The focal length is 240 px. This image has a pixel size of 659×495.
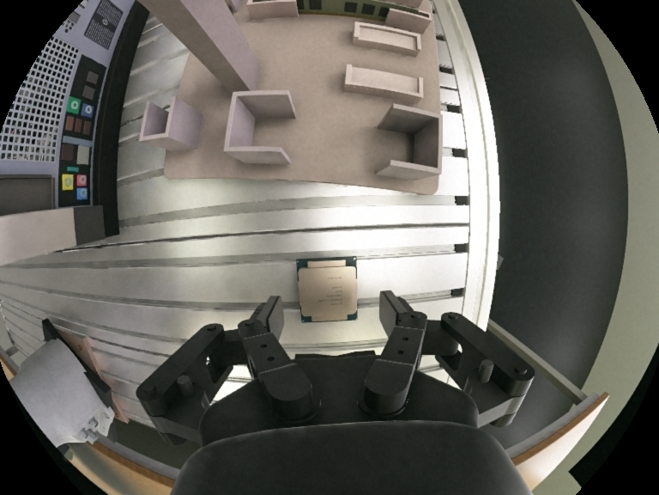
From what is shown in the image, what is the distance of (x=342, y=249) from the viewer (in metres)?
0.180

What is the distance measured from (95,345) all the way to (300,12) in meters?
0.446

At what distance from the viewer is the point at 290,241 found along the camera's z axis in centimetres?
17.7

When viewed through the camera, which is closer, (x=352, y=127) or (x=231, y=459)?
(x=231, y=459)

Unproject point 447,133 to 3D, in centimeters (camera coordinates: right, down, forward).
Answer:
(9.6, -9.3, 16.4)

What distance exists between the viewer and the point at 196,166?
0.158 meters

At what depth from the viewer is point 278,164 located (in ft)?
0.526

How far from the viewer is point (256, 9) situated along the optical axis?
4.80 inches

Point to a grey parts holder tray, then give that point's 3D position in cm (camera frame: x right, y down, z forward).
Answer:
(377,84), at (3.5, -11.6, 14.2)

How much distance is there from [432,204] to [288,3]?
204 mm

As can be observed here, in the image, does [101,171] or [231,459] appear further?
[101,171]

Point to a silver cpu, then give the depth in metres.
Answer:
(323, 278), 0.176 metres

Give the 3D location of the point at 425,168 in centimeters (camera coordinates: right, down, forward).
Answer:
(5.4, -4.4, 12.3)

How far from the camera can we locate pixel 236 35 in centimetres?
9.4

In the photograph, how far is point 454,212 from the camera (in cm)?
17.6

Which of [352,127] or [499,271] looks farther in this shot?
[499,271]

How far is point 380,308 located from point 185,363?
11.8 cm

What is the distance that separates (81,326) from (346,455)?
38.8 centimetres

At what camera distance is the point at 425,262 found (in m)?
0.182
